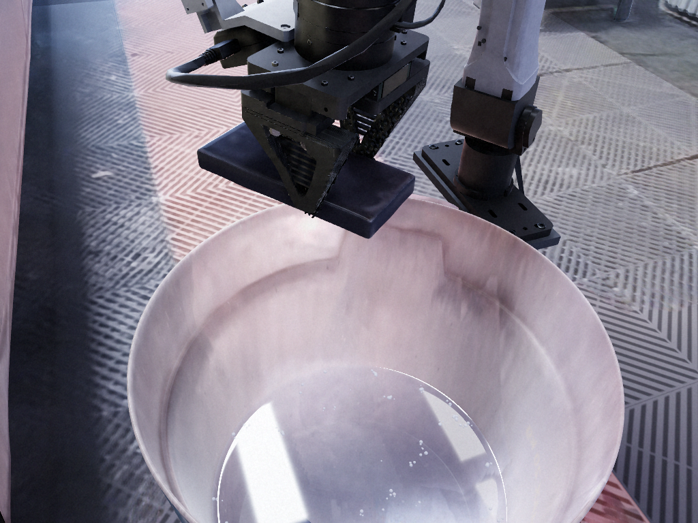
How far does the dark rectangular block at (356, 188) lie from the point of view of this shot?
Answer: About 380 mm
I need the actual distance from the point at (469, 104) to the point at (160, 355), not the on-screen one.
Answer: About 382 mm
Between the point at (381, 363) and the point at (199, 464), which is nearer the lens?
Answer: The point at (199, 464)
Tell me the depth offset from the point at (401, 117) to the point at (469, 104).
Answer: About 193 mm
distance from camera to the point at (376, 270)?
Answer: About 536 mm
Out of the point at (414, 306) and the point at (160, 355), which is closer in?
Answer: The point at (160, 355)
